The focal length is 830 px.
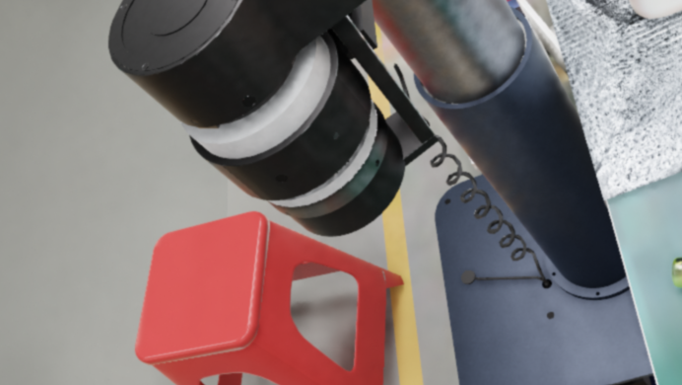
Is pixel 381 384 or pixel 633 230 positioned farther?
pixel 381 384

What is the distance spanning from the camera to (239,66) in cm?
39.5

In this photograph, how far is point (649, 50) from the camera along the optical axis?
3.236ft

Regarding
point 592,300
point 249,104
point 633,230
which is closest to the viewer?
point 249,104

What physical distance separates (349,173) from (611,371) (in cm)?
99.7

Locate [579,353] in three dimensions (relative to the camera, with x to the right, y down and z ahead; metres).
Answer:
(0.395, 0.268, 1.359)

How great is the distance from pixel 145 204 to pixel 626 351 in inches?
65.21

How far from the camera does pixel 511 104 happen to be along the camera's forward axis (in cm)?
98.3

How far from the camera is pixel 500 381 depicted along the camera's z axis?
4.622ft

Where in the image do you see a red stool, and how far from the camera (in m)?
[245,302], 1.517 m

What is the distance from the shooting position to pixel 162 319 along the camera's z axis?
1.608 meters

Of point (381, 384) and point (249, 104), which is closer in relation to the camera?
point (249, 104)

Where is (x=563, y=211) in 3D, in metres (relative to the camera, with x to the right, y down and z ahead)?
(0.318, 0.028, 1.176)

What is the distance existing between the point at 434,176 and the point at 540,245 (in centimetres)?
75.0

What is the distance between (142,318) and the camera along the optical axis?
5.371ft

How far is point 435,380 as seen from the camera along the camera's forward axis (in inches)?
70.16

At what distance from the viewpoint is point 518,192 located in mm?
1140

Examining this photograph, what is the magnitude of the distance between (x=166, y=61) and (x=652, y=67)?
2.440 feet
